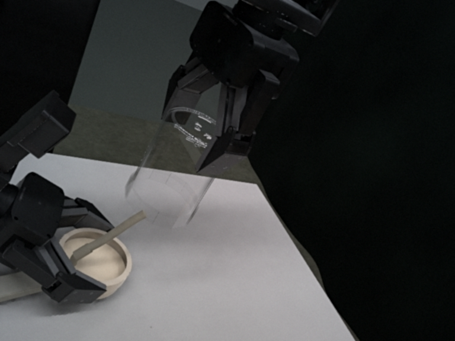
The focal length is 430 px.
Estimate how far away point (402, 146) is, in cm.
165.5
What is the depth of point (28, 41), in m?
0.727
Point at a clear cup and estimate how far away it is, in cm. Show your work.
Position in the image: (178, 190)
Edge pixels: (147, 221), (207, 115)
Size in pixels = sqrt((207 - 147)**2 + (221 - 115)**2) = 122 px
Real size ~ 11.7 cm
Distance from the camera = focal length * real size / size in pixels = 430 * 11.7 / 122 = 41.2 cm
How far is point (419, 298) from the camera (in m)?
1.491
